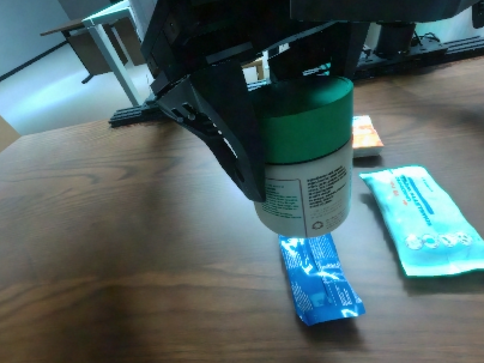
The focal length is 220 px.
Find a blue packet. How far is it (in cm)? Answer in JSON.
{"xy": [306, 273], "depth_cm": 22.1}
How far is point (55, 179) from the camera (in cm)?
47.8
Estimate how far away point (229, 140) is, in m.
0.10
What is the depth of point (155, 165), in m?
0.44
